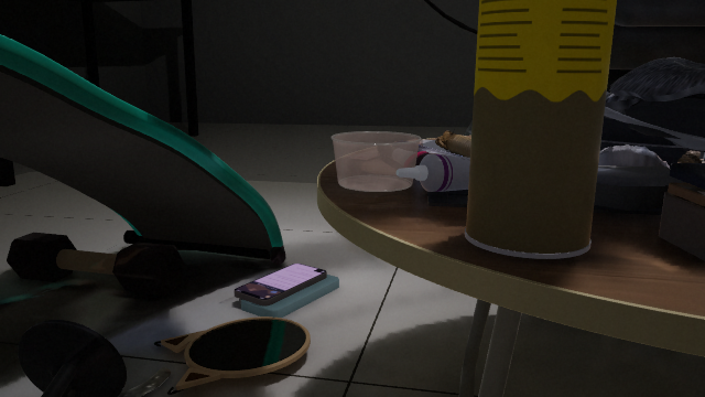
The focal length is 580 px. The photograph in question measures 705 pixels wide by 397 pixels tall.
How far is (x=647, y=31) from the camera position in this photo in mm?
783

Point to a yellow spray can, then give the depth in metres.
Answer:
[519, 44], 0.265 metres

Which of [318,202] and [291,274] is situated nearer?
[318,202]

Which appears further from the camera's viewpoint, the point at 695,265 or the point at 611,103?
the point at 611,103

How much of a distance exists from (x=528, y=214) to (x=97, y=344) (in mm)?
514

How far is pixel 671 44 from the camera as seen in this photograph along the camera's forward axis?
0.786 metres

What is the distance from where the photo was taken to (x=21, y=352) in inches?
25.07

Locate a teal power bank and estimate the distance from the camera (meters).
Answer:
[294,300], 0.896 meters

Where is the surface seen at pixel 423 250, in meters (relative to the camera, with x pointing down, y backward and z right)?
(0.027, -0.298, 0.036)

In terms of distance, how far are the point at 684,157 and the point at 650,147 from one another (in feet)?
0.178

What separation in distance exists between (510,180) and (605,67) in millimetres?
68

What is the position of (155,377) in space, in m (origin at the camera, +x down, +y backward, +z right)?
(0.217, -0.702, -0.238)

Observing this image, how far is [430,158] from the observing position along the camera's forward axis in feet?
1.312

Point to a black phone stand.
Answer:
[42,358]

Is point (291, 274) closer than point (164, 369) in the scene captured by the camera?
No

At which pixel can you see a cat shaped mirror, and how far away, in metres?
[226, 356], 0.724 metres

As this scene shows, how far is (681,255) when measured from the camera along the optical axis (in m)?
0.293

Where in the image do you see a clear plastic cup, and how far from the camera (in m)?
[365,153], 0.410 m

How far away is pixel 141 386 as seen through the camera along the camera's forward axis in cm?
68.4

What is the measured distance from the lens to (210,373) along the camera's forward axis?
68.5cm

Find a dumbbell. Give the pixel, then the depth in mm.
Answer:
(52, 249), 1007 mm

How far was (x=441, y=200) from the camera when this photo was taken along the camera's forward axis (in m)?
0.392

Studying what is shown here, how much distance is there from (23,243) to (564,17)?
3.375 ft
